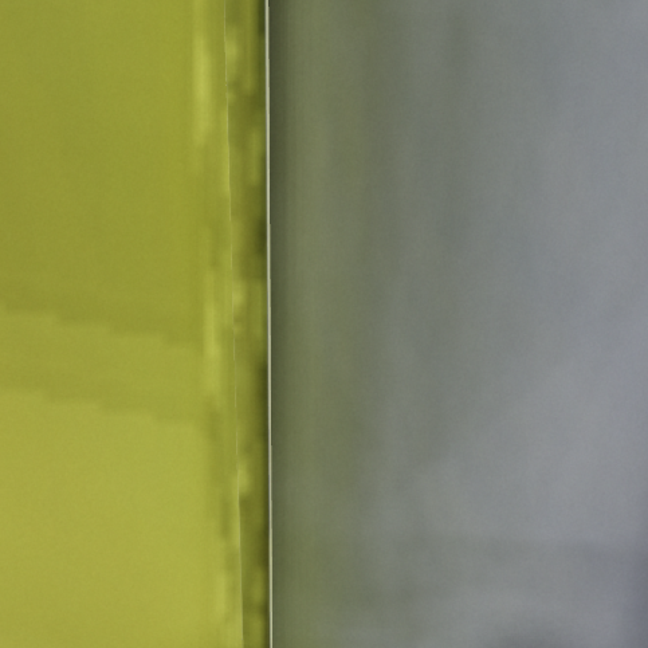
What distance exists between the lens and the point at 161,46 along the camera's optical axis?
0.267 ft

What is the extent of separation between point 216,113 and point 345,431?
0.103ft

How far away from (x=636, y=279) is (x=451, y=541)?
31mm

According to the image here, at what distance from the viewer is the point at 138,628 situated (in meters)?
0.117

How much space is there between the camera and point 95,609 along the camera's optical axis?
0.117m

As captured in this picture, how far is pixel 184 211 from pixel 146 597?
43 millimetres

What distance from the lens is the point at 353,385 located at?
0.323ft

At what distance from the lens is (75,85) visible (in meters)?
0.085

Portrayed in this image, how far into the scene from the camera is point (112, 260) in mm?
93

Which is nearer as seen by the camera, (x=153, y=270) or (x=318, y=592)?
(x=153, y=270)

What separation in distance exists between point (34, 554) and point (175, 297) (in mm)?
37

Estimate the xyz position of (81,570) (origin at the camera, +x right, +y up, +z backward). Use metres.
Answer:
(-0.023, -0.024, -0.115)

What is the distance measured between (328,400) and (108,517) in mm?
25

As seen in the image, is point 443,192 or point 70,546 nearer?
point 443,192

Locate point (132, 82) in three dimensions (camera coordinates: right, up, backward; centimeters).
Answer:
(-1.3, 1.6, -8.4)

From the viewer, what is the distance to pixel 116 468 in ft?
0.346

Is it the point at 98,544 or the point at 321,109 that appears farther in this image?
the point at 98,544

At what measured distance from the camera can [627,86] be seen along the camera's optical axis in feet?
0.258

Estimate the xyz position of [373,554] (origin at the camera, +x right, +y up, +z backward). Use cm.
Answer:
(0.4, -2.1, -10.9)

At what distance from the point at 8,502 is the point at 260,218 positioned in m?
0.053

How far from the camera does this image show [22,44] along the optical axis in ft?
0.277
